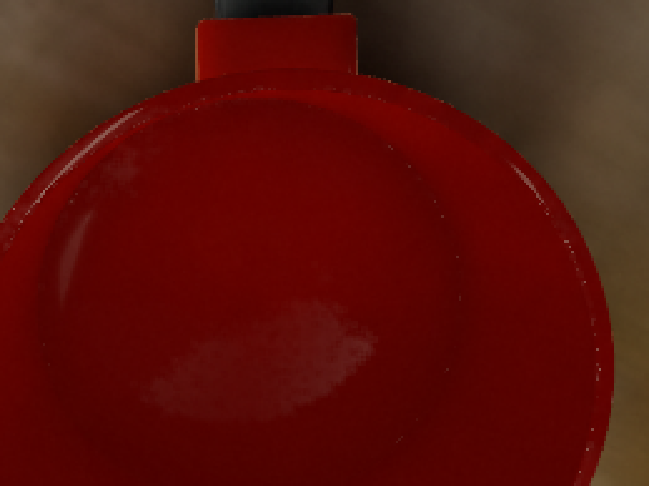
Between the surface at (372,93) and the surface at (487,264), the one closer to the camera is the surface at (372,93).
The surface at (555,424) sits 9 cm from the camera.
How much farther the surface at (610,266) is than the surface at (191,457) from the camera: 2 cm.
From the viewpoint of this photo, the red measuring cup at (412,394) is 12 cm away.
The camera is separated from the surface at (602,48) by 11 cm.
From where the picture was taken, the surface at (439,166) is about 10 cm away.
